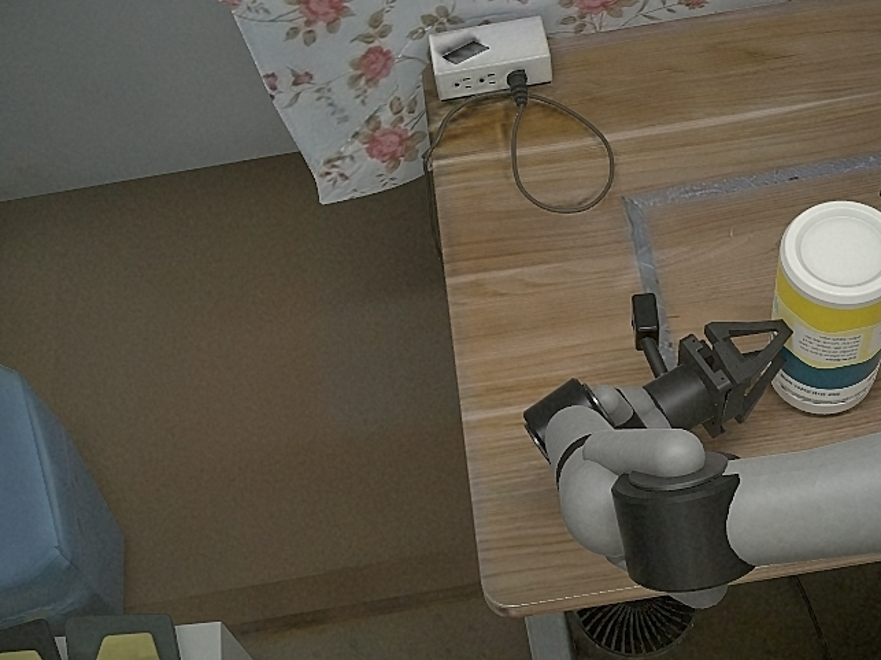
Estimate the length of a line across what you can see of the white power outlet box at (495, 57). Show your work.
Actual size ≈ 14.0 cm
Edges: (433, 68), (549, 48)
Apparent size = √((549 - 433)² + (68 - 48)²) = 118 px
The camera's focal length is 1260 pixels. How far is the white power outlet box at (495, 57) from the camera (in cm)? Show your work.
Distance from the camera = focal length · actual size / apparent size = 1260 · 14.0 / 118 = 149.5 cm
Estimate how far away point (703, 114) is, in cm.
148.6
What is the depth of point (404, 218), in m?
2.545
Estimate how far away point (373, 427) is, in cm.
229.9
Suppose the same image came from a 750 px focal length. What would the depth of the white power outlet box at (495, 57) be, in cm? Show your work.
Distance from the camera = focal length · actual size / apparent size = 750 · 14.0 / 118 = 89.0 cm
